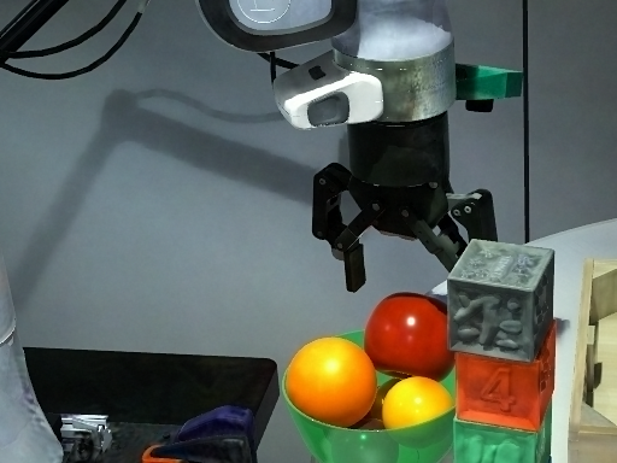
Q: Depth estimate for the grey cube at [501, 274], please. (Unit: metres)
A: 0.79
Q: camera to the red cube at [495, 387] longer than camera to the spot at pixel [257, 239]? (yes/no)
A: no
Q: Which is closer to where the photo was taken from, the spot at pixel [409, 42] or the spot at pixel [498, 214]?
A: spot at pixel [409, 42]
Q: Which is farther away in this picture, the spot at pixel [52, 299] or the spot at pixel [200, 410]?
A: spot at pixel [52, 299]
Q: Compute the depth of the spot at pixel [5, 100] in camera coordinates. (Unit: metres)
A: 1.89
